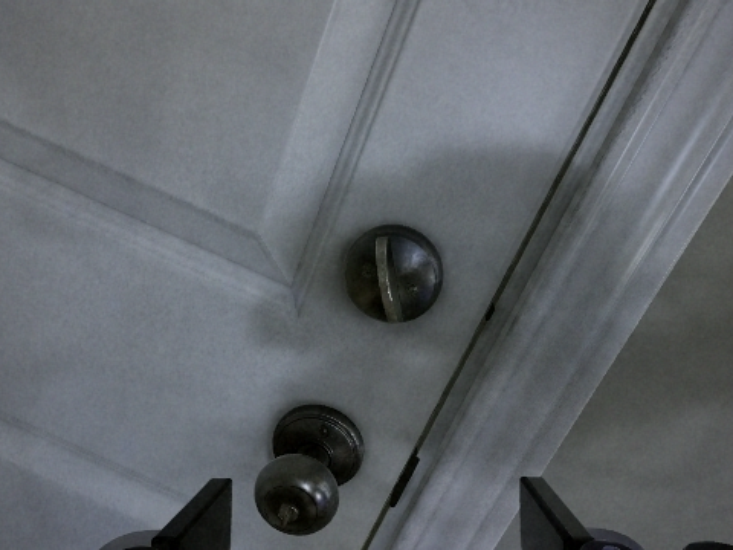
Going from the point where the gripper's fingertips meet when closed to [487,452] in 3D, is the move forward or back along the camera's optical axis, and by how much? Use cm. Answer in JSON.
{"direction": "forward", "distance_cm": 13.3}

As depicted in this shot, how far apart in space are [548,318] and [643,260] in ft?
0.191

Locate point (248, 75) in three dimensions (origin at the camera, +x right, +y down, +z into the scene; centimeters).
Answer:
(-6.8, -11.7, 26.8)

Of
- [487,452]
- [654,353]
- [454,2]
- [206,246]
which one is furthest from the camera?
[206,246]

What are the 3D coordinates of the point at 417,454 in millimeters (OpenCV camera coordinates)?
(37, 126, 317)

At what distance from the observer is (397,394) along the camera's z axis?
0.306 metres

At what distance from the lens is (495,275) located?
0.272m

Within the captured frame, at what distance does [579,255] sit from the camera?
0.245 metres

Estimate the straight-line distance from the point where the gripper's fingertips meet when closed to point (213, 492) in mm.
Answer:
53

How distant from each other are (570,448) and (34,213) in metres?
0.390

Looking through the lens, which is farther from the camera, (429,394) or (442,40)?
(429,394)

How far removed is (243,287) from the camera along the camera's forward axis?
308 millimetres

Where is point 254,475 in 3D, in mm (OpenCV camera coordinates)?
(-84, 151, 346)

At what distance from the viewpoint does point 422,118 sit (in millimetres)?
256

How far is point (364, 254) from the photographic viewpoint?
273 mm

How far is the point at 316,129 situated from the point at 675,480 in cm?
31.6

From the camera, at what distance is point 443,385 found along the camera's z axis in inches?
11.73

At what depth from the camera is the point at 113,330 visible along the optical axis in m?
0.333

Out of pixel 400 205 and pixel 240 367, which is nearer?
pixel 400 205

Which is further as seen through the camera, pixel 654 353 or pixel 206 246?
pixel 206 246

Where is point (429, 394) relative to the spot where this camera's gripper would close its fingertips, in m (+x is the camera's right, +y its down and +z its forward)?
(0.039, 0.010, 0.151)

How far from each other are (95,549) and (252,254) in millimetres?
305

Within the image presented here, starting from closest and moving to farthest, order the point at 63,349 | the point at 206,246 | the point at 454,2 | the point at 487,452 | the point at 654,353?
the point at 454,2 → the point at 654,353 → the point at 487,452 → the point at 206,246 → the point at 63,349

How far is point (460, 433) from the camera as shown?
0.942 ft

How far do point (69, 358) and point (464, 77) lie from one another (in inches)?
13.28

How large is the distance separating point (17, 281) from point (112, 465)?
16.1 centimetres

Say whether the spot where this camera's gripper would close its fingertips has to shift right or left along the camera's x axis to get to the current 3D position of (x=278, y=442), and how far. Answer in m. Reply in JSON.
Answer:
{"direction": "left", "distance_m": 0.066}
